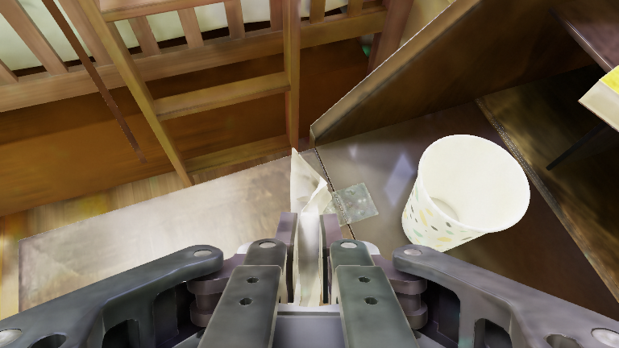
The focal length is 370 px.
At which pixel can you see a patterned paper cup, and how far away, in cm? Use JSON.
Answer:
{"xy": [455, 201], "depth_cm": 38.7}

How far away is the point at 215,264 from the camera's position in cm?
10.3

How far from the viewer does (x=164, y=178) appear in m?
1.311

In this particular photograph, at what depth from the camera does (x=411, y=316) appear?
104 millimetres

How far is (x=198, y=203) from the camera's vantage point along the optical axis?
40.2 centimetres

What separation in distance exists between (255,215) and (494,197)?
0.236 m

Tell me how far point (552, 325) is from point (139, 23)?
34.76 inches

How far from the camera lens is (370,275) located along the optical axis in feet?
0.277

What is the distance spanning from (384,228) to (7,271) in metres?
1.288

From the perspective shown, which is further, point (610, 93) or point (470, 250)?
point (470, 250)

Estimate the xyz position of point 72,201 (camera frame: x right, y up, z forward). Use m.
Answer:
(-0.811, -0.095, 1.258)

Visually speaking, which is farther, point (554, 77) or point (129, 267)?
point (554, 77)

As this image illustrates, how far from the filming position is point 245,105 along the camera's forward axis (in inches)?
44.96

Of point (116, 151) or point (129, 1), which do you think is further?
point (116, 151)

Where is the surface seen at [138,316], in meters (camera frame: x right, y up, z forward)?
(-0.041, -0.034, 0.088)

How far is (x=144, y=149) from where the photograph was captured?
3.822 ft

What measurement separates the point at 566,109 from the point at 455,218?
0.228m

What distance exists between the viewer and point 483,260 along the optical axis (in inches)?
14.82
